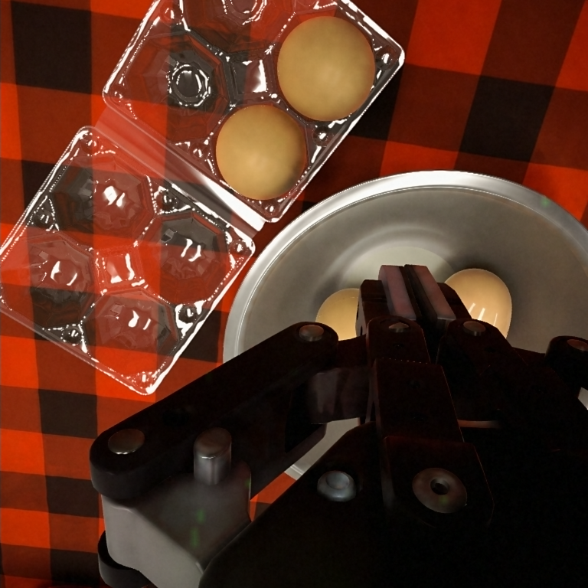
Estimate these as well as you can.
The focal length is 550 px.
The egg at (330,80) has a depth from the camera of 23 cm.
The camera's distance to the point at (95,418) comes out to 39 cm.
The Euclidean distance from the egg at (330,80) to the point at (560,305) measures 17 cm.
